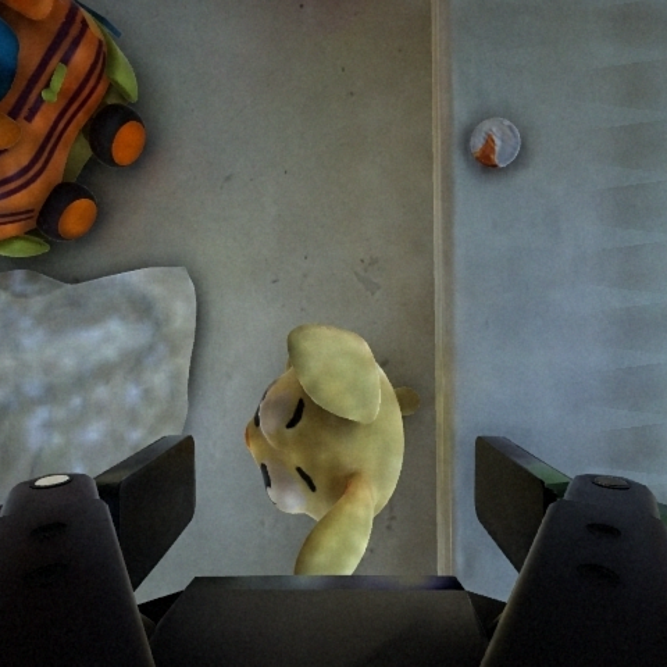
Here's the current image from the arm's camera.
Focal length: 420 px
**Question:** What's the remaining forward stroke to the small white-orange disc? In m, please.
**Answer:** 0.017 m forward.

**Question:** How far is the spot at [229, 4] from the end of the gripper fingers? In m, please.
**Answer:** 0.230 m.

**Question:** if the hand moves 0.054 m straight ahead, does it still fall short of the spot at [142, 432]
**Answer:** yes

**Question:** Which way is the small white-orange disc from the fingertips, left or right, and how far? In m, please.
**Answer:** 0.053 m right, approximately.

**Question:** Does the spot at [619, 434] lie on the left-hand or right-hand side of the gripper?
**Answer:** Right, I think.

